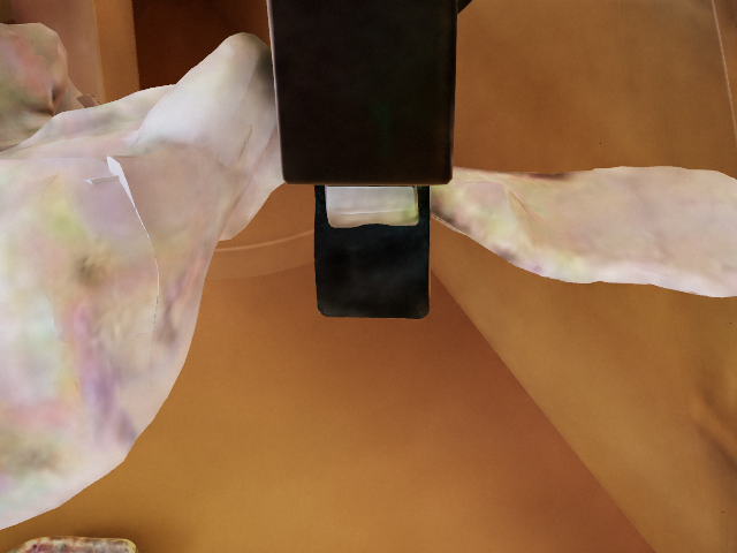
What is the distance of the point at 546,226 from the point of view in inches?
12.01

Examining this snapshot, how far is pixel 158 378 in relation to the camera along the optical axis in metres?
0.265

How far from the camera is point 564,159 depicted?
56.0 centimetres

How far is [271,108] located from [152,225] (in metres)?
0.032

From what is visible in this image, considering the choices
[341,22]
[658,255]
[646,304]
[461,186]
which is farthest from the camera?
[646,304]

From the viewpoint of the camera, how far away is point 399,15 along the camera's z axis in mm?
213

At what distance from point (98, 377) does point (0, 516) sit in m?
0.029

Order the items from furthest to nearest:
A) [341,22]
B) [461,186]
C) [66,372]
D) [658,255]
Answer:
[658,255], [461,186], [66,372], [341,22]

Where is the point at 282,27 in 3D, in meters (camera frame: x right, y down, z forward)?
(-0.012, -0.035, 0.215)

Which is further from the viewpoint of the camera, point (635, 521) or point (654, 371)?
point (635, 521)

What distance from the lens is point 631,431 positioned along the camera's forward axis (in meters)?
0.581

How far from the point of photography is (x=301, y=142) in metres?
0.233

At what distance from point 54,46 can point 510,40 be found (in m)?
0.266

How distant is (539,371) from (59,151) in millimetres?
405

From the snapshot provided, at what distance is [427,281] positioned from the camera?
0.283m

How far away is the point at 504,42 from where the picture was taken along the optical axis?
57.6 centimetres

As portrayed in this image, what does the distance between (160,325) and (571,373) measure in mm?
374

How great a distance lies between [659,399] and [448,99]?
0.350 metres

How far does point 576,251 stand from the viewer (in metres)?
0.301

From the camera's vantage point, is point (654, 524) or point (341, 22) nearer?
point (341, 22)

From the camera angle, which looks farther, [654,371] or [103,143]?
[654,371]

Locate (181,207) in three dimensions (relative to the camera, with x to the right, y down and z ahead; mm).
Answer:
(-30, -11, 248)

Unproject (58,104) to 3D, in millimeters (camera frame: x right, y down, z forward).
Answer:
(-68, -38, 338)
